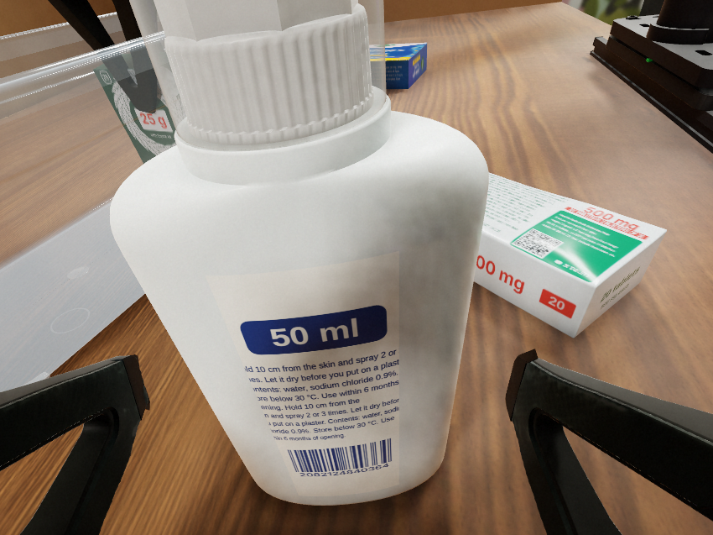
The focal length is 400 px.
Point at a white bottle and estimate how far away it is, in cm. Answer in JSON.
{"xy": [391, 204], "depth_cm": 5.2}
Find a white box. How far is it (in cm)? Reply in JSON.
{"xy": [549, 280], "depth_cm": 14.8}
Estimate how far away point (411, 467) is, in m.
0.105
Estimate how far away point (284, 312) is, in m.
0.062
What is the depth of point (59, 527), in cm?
7.5
